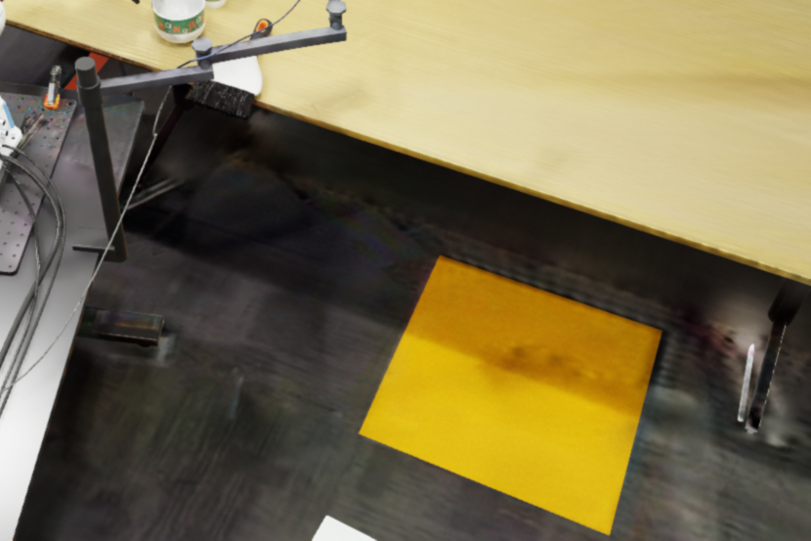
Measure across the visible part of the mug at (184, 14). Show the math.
True size: about 11.7 cm
Edges: (152, 14), (204, 14)
Apparent size = 204 - 152 = 52 px
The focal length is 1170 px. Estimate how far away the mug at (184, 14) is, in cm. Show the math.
Depth = focal length * true size / apparent size = 1170 * 11.7 / 52 = 263.2 cm
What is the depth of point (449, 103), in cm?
256.3
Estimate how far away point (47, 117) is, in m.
2.417
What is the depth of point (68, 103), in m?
2.446
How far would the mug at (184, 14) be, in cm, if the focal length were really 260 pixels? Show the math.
Depth = focal length * true size / apparent size = 260 * 11.7 / 52 = 58.5 cm
